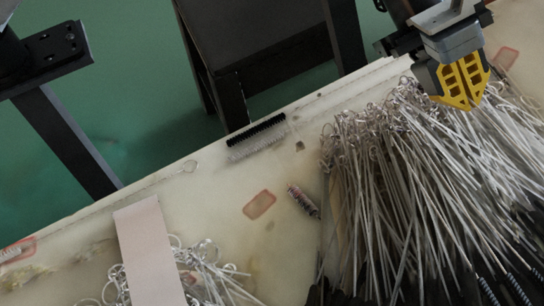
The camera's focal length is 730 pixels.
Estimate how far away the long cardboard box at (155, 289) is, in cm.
70.2
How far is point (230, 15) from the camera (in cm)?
137.2
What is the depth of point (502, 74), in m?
0.83
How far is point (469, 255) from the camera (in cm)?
60.2
